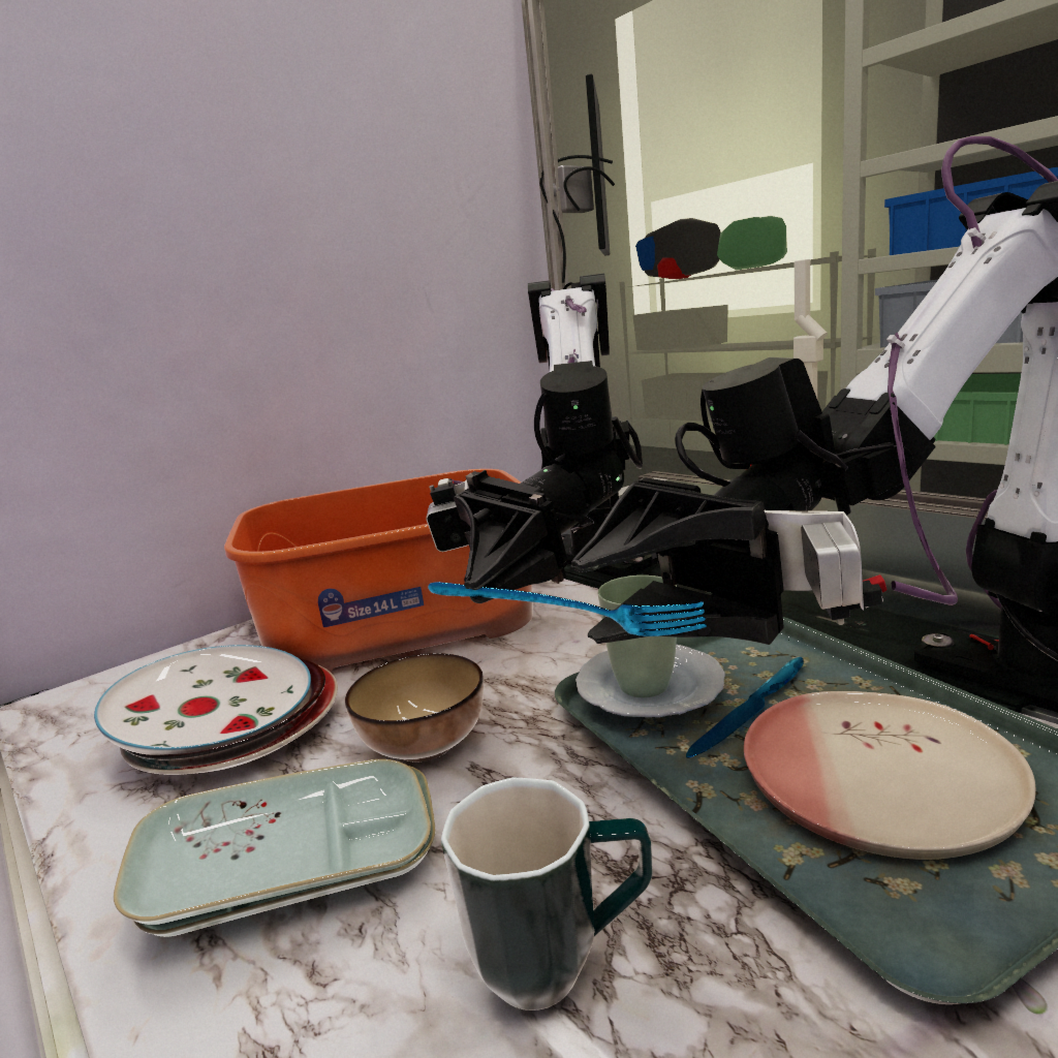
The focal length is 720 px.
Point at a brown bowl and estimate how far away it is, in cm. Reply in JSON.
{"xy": [423, 689], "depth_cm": 75.1}
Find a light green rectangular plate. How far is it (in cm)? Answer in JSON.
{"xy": [301, 832], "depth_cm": 56.8}
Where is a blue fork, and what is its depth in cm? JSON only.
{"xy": [632, 621], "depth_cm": 46.1}
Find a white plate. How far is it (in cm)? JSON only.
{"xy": [216, 686], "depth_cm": 79.0}
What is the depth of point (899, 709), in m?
0.66
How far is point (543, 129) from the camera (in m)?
1.33
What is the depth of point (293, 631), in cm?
84.8
